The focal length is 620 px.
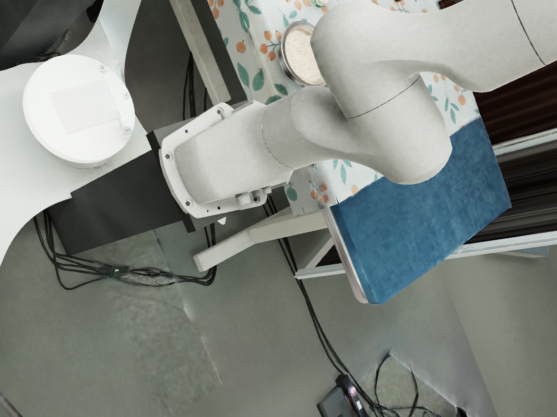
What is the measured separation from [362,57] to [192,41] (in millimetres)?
1279

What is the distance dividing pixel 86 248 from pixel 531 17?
3.783 ft

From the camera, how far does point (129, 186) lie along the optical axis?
48.76 inches

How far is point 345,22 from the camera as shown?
2.435 ft

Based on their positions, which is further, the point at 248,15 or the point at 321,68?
the point at 248,15

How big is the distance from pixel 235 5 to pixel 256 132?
0.40 m

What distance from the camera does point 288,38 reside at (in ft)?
3.84

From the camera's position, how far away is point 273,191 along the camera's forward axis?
1.09 metres

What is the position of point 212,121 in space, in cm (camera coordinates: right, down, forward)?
(-11.0, -14.6, 103.5)

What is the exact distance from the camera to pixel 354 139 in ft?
2.68

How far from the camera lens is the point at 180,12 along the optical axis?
6.273ft

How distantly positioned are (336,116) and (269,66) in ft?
1.27

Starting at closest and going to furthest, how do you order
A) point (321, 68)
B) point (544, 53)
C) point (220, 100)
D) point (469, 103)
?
point (544, 53)
point (321, 68)
point (469, 103)
point (220, 100)

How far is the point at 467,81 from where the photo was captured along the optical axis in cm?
71.5

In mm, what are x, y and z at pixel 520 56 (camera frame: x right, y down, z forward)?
(269, -169, 681)

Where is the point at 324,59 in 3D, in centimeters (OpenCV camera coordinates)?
(5.8, -18.6, 76.9)

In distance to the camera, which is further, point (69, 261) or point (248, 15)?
point (69, 261)

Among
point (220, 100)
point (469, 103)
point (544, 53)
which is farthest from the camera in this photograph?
point (220, 100)

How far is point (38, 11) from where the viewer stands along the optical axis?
4.223ft

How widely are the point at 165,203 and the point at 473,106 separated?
855mm

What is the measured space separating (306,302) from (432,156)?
1.33m

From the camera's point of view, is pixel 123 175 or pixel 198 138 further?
pixel 123 175

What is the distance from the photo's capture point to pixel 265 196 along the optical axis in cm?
107.7
